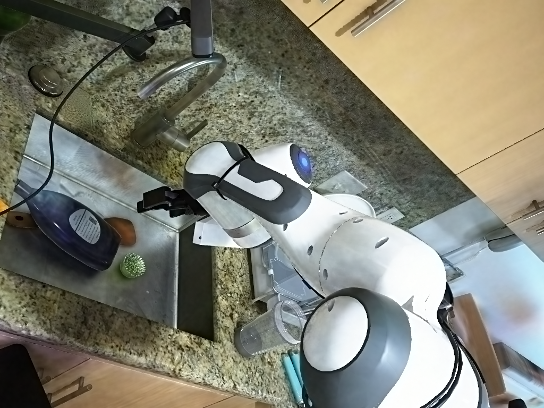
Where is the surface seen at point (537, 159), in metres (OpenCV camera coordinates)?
(0.566, -0.094, 1.155)

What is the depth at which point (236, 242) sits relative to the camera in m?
0.840

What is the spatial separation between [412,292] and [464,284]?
73.72 inches

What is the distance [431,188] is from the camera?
169.0 centimetres

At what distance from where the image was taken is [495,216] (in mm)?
1878

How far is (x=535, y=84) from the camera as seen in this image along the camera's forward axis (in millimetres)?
985

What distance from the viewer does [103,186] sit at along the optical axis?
1.363 m

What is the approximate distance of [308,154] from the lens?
1.522 m

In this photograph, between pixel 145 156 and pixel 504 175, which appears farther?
pixel 145 156

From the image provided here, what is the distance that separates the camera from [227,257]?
140.3cm

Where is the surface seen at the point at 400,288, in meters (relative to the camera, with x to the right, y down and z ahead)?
(0.125, 0.082, 0.528)

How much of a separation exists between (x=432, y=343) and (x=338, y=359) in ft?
0.306

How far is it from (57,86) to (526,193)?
3.557ft

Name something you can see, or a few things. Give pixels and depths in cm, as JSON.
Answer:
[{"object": "blue bottle", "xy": [80, 240], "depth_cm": 119.4}, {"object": "tap spout", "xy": [174, 73], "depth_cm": 103.9}, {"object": "green scrubber", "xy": [132, 271], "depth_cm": 130.4}, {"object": "clear drinking cup", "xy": [250, 342], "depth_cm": 123.7}, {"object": "metal tap fixture", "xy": [181, 147], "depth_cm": 135.4}]

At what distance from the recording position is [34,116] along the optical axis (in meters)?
1.124

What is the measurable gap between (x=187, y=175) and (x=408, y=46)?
1.400ft

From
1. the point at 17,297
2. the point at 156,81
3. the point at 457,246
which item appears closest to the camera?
the point at 17,297

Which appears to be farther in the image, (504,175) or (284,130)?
(284,130)
